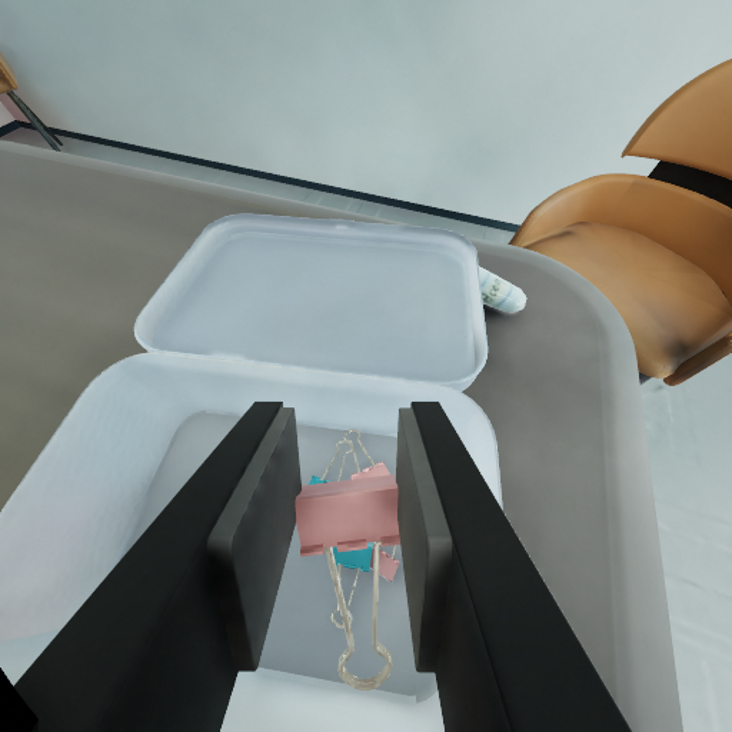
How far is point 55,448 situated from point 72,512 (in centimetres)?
3.9

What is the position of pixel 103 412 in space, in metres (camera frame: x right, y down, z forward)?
(-0.153, 0.027, 0.179)

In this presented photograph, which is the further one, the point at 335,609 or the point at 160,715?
the point at 335,609

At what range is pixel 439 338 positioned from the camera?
0.210m

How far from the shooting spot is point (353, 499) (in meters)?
0.072

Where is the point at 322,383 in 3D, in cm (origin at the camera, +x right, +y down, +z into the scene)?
(-2.6, 1.1, 18.3)

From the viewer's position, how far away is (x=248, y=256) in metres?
0.260

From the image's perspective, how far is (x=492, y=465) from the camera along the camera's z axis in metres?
0.149

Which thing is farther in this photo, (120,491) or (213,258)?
(213,258)

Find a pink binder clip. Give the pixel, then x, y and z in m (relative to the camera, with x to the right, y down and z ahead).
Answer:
(328, 525), at (-0.009, 0.038, 0.074)

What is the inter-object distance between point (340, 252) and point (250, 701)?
280 mm

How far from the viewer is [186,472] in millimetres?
223

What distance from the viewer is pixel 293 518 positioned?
7.0 centimetres

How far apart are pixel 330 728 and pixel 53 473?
0.574 feet

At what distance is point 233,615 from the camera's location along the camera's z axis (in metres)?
0.042

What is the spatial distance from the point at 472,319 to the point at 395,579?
6.93 inches

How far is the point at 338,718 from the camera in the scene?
13.6 centimetres

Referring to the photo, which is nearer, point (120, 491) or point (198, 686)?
point (198, 686)
